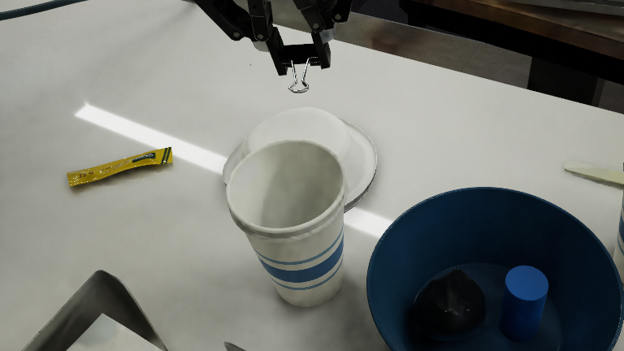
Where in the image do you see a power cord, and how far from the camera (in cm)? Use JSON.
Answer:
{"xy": [41, 6], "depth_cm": 75.2}

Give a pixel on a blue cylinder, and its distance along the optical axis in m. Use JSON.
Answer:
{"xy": [530, 280], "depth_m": 0.453}

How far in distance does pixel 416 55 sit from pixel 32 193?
163.4cm

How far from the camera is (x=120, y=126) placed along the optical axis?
729 millimetres

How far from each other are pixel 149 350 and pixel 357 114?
35.7 cm

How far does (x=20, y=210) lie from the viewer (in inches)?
25.95

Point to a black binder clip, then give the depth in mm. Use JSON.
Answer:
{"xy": [293, 52], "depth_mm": 534}

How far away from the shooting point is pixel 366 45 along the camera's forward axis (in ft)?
7.20

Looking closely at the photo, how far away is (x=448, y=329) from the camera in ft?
1.47

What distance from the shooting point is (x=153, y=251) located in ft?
1.97

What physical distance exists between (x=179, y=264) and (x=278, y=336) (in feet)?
0.40

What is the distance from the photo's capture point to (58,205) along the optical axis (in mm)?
657

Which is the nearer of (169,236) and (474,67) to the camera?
(169,236)

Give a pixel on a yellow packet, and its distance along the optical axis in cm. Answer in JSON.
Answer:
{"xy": [108, 169], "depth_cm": 67.8}

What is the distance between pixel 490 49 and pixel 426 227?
1705 millimetres

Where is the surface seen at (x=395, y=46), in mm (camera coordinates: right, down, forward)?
(281, -435, 2166)

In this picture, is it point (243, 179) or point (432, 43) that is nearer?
point (243, 179)

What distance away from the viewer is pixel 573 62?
983mm

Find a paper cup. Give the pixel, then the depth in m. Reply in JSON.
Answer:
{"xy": [269, 201], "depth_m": 0.525}

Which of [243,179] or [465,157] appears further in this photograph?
[465,157]

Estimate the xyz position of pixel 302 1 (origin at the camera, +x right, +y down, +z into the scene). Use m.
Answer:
(-0.007, -0.129, 0.476)

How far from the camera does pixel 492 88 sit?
689mm
